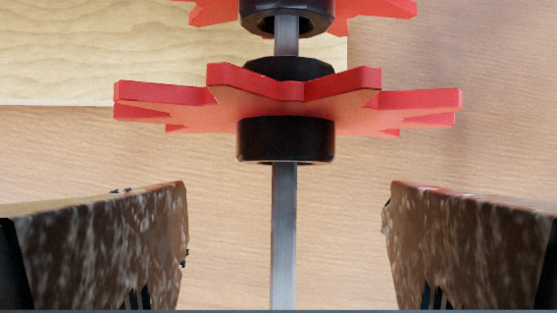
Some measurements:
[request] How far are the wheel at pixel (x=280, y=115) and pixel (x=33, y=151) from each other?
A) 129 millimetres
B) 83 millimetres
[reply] A
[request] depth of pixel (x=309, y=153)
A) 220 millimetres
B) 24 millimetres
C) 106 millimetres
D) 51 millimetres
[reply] C
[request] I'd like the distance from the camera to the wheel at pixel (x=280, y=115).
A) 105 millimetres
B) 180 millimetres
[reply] A
